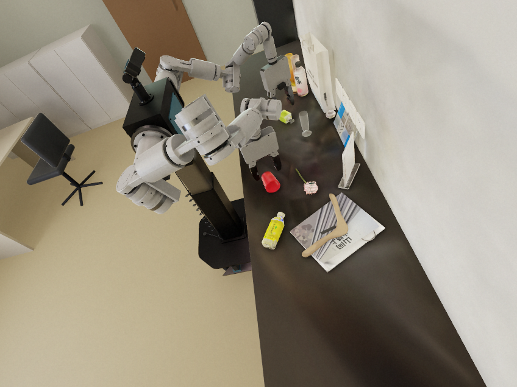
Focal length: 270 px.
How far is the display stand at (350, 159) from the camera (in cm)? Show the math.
Physical size: about 21.6 cm
Endpoints: (347, 189), (353, 140)
Size in pixels = sqrt((353 - 347)^2 + (189 - 140)^2) = 49 px
Depth = focal length * physical size / size in pixels = 270 * 21.6 / 49 = 119.0 cm
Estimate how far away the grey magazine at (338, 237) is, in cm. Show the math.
Physical size: about 29.8 cm
Endpoints: (318, 263), (362, 209)
Size in pixels = sqrt((362 - 318)^2 + (263 - 209)^2) = 70 px
Depth = focal length * physical size / size in pixels = 270 * 29.8 / 70 = 114.9 cm
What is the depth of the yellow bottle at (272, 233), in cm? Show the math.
Physical size: about 15.6 cm
Endpoints: (267, 248), (280, 216)
Size in pixels = sqrt((280 - 267)^2 + (248 - 216)^2) = 35 px
Depth = focal length * physical size / size in pixels = 270 * 15.6 / 35 = 120.3 cm
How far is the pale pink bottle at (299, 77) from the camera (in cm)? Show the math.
Physical size: about 18.2 cm
Endpoints: (298, 67), (303, 96)
Size in pixels = sqrt((303 - 298)^2 + (96 - 67)^2) = 29 px
Depth = focal length * physical size / size in pixels = 270 * 18.2 / 29 = 169.4 cm
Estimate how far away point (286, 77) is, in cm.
148.2
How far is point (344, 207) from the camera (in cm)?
118.5
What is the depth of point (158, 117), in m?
1.03
